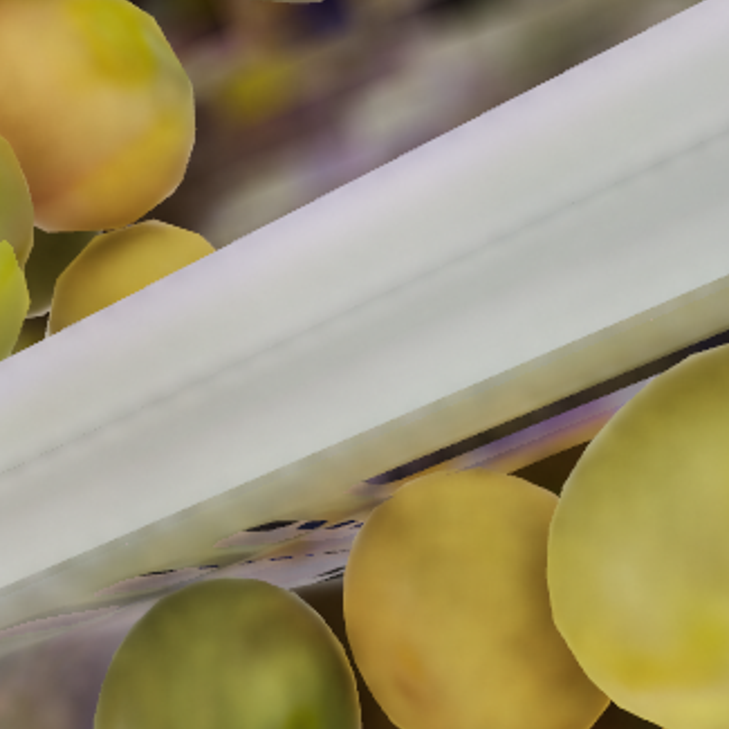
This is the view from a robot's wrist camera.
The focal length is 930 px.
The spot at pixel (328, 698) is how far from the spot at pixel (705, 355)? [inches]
Straight line: 4 inches.
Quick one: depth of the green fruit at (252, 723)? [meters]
I'd say 0.16 meters.
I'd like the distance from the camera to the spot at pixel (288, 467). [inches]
It's 4 inches away.
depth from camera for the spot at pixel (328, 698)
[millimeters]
Roughly 174 millimeters.
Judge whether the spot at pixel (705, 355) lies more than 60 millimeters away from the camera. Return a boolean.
True
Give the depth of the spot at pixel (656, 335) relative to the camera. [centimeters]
About 11 centimeters.
